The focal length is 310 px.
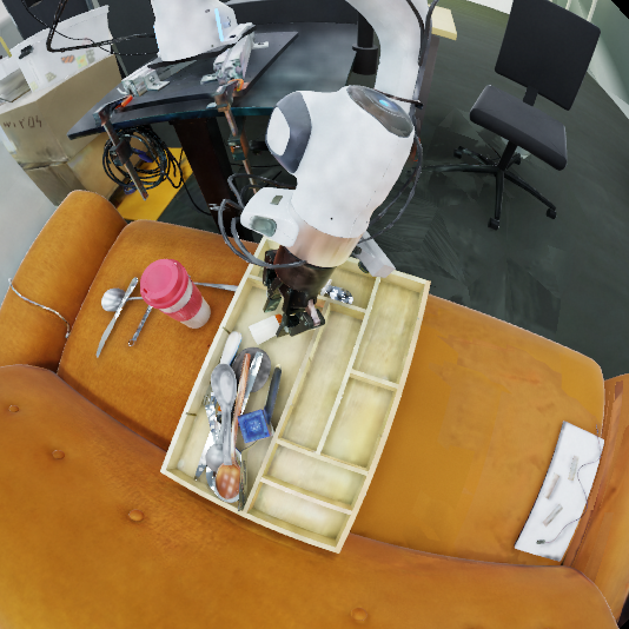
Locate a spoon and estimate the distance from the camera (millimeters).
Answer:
(226,383), 461 millimeters

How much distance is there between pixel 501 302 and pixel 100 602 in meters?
1.44

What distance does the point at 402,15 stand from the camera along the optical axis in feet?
0.67

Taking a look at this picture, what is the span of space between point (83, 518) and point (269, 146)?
20.94 inches

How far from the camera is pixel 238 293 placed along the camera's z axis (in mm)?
500

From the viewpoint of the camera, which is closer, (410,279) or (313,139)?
(313,139)

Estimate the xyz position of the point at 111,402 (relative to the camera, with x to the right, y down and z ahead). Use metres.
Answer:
(-0.476, 0.207, 0.596)

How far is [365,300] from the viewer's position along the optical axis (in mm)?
517

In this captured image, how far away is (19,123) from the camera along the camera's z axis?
734mm

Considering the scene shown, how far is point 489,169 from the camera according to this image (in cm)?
129.2

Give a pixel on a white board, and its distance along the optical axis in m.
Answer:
(582, 463), 0.463 m

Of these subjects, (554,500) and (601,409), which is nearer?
(554,500)

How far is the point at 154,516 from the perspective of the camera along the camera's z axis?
0.34 m

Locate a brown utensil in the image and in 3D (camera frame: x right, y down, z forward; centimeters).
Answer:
(229, 487), at (-12.4, 25.7, 39.8)

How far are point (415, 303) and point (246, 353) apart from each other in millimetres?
292

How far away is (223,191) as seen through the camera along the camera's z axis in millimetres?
697

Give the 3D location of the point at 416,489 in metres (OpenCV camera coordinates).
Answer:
(0.201, 0.334, 0.508)

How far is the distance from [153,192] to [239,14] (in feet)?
3.60

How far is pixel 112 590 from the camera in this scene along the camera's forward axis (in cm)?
19.6

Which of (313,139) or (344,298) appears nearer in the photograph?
(313,139)
